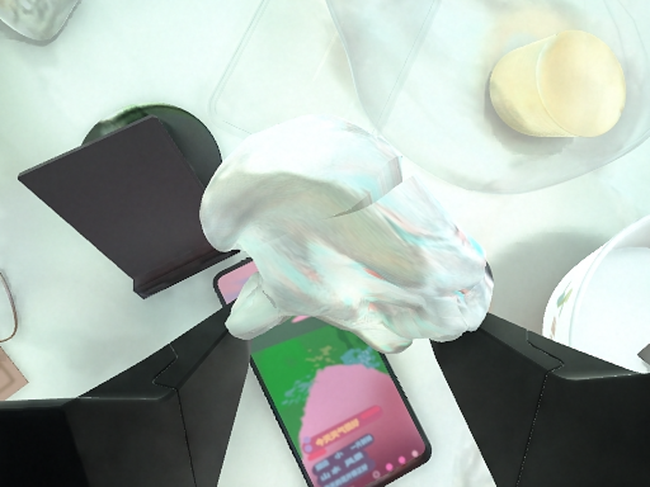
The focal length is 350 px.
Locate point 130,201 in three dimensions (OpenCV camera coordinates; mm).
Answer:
(-97, -21, 172)

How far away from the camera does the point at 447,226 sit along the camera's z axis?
0.261 ft

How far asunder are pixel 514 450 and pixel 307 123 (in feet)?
0.338

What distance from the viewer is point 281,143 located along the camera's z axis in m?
0.102

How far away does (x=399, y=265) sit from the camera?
84 mm

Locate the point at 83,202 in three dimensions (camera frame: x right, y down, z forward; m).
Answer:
(-0.114, -0.020, 0.164)

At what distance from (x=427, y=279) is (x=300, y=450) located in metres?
0.181

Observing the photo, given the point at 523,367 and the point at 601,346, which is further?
the point at 601,346

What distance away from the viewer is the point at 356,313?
0.097 meters

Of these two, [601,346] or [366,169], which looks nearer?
[366,169]

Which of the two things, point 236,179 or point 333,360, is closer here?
point 236,179

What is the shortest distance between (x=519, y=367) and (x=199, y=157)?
0.217m

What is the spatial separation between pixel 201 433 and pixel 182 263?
14.6 cm

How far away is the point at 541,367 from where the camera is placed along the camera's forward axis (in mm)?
63

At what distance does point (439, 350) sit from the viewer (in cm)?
10.0

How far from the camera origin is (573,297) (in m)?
0.166

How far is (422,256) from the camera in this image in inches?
3.22

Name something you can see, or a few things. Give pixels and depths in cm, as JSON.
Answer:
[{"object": "crumpled white tissue", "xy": [373, 228], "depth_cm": 8.8}, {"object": "black phone stand", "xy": [159, 241], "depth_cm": 19.2}]
